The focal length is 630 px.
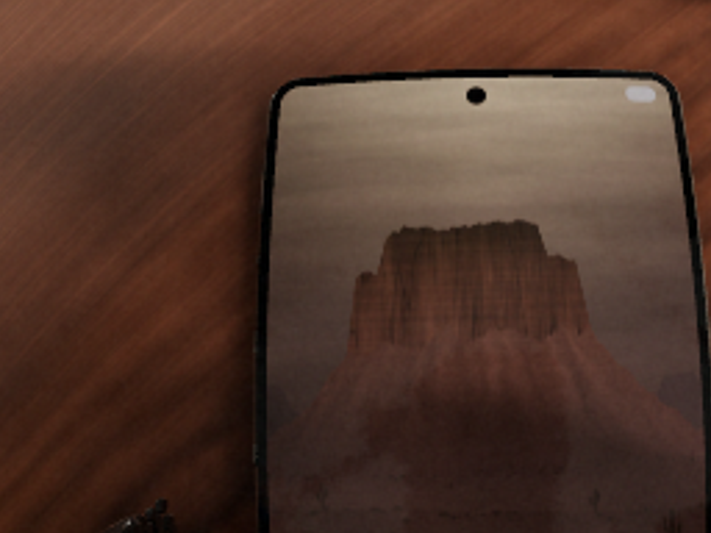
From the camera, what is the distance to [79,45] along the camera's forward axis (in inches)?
5.58

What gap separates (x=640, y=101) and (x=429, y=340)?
0.058m

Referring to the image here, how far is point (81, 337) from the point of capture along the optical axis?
12.3 centimetres

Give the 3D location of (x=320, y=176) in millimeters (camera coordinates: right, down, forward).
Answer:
(-6, -16, 111)

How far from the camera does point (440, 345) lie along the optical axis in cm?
10.1

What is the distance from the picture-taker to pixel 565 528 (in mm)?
90

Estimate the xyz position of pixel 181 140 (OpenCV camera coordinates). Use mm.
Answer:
(-37, -26, 129)

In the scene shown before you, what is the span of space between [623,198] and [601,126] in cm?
1.4

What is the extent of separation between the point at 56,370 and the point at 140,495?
0.103 ft

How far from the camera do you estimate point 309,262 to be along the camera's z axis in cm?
10.8

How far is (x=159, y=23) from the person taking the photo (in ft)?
0.454

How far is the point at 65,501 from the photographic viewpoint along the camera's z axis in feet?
0.378

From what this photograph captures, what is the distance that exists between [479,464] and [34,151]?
119 mm

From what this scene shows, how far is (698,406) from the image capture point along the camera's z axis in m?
0.091

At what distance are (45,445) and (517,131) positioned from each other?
0.112 meters

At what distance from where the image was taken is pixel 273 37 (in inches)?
5.17

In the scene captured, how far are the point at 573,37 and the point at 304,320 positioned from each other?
0.078 meters

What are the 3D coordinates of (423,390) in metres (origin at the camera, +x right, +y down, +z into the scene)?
(0.011, 0.020, 0.099)
